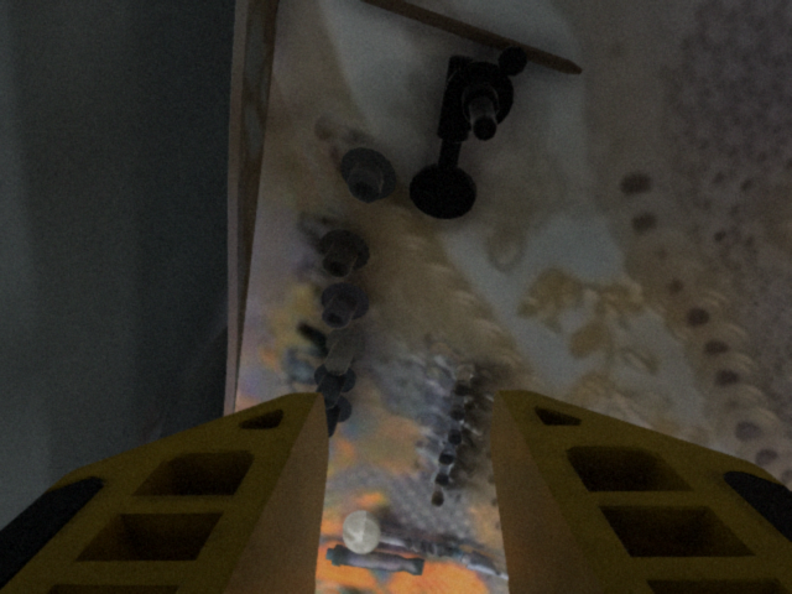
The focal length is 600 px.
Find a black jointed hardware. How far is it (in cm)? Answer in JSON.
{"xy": [485, 84], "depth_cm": 15.1}
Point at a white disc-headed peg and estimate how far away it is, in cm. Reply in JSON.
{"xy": [364, 530], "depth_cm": 23.6}
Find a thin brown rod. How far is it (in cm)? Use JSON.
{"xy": [473, 32], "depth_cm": 15.7}
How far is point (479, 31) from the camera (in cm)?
15.7
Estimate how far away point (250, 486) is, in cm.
6.6
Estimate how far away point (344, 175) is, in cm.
17.9
